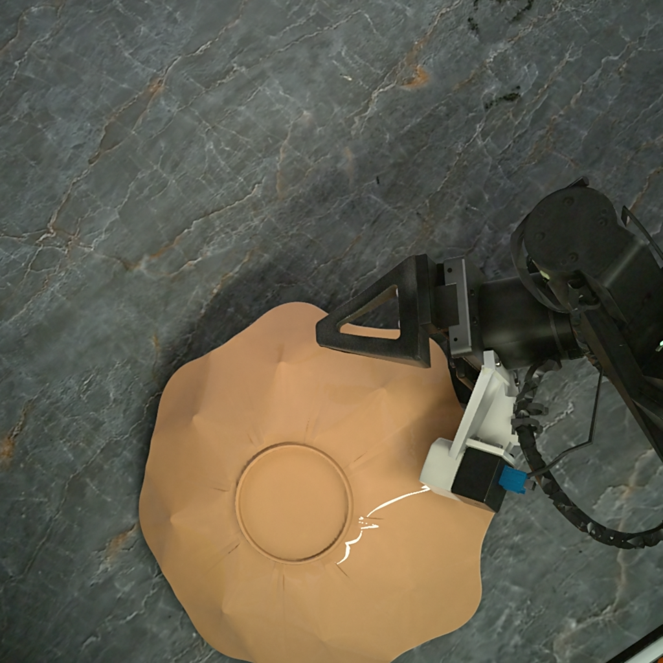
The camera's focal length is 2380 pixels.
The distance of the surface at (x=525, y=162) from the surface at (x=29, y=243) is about 1 foot.
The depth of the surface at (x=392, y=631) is 5 feet.
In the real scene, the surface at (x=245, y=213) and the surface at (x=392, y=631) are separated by 1 foot, point to point.
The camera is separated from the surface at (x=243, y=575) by 5 feet.
